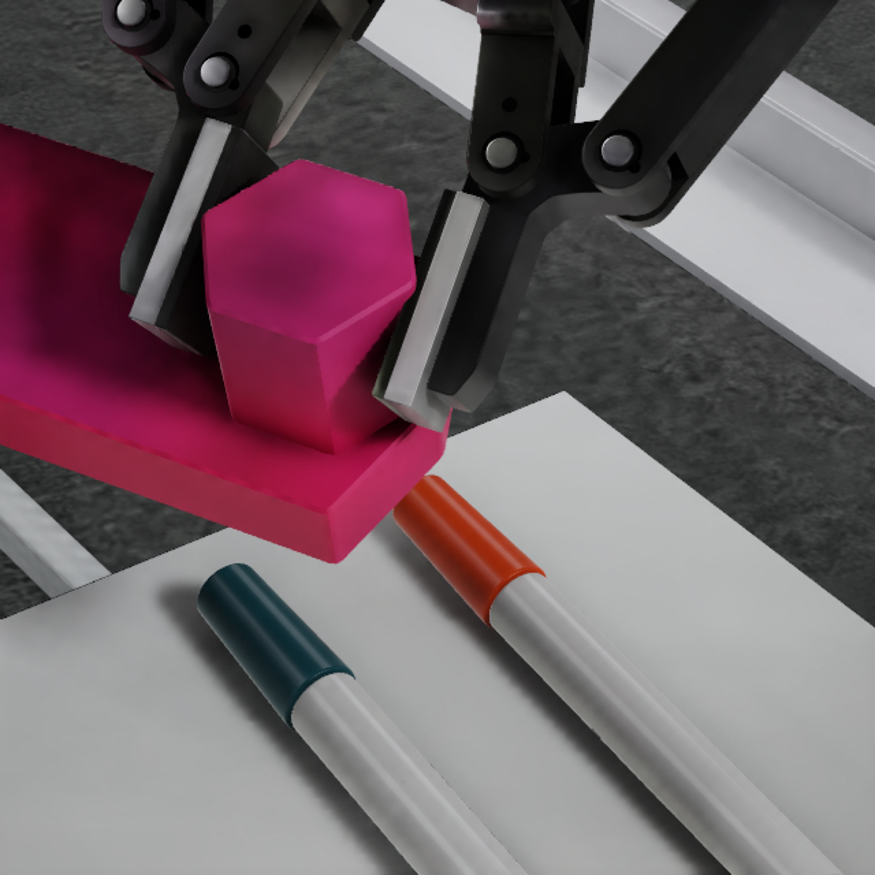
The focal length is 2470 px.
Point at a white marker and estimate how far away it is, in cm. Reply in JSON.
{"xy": [730, 836], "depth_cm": 46.5}
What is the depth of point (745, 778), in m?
0.474
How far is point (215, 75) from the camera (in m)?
0.416
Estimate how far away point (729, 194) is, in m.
0.827
